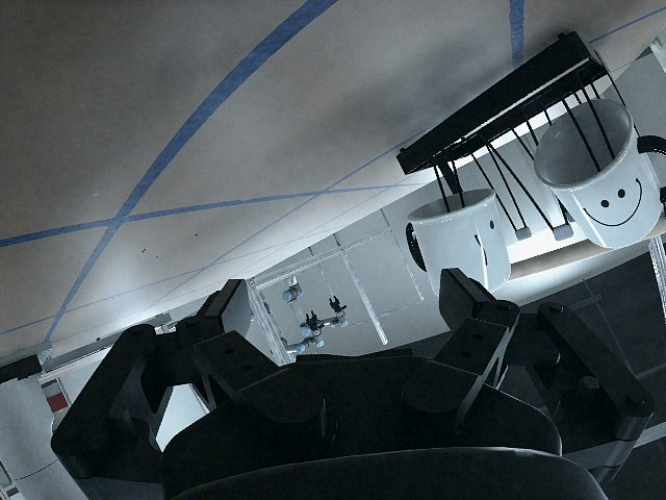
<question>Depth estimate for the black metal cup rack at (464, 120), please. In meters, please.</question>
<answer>Roughly 0.271 meters.</answer>
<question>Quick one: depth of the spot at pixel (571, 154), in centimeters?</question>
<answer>Around 25.1 centimeters.</answer>
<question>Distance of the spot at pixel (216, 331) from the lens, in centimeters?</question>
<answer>9.8 centimeters.</answer>
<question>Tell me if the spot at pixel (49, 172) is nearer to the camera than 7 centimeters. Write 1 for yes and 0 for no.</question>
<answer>0</answer>
